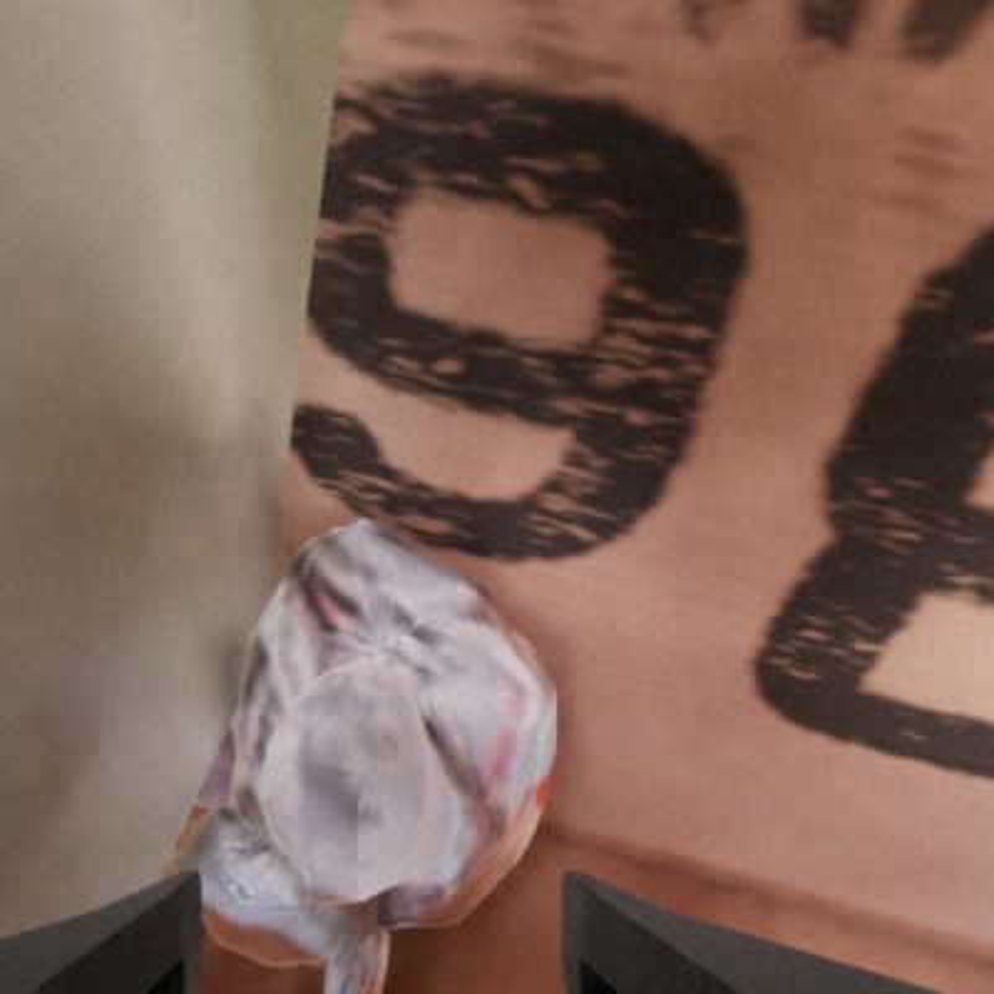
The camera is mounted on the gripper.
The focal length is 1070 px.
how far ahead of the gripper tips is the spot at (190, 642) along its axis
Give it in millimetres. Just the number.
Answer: 67
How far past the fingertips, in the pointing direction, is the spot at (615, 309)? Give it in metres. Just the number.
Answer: 0.036
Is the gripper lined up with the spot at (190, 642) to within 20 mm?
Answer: no
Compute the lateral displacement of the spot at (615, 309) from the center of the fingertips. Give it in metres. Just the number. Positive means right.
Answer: 0.040
